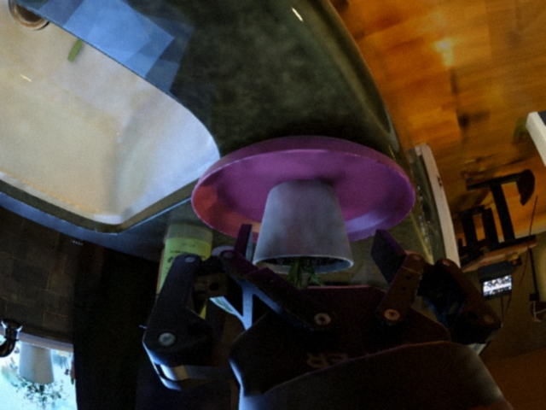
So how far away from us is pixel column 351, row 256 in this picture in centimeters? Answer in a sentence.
In camera coordinates, pixel column 351, row 256 has a depth of 16.6 centimetres.

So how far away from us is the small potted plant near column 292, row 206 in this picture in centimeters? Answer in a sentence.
In camera coordinates, the small potted plant near column 292, row 206 has a depth of 17.2 centimetres.

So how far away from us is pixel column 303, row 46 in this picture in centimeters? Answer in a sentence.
In camera coordinates, pixel column 303, row 46 has a depth of 8.9 centimetres.

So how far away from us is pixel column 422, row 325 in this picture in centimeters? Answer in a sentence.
In camera coordinates, pixel column 422, row 325 has a depth of 7.3 centimetres.

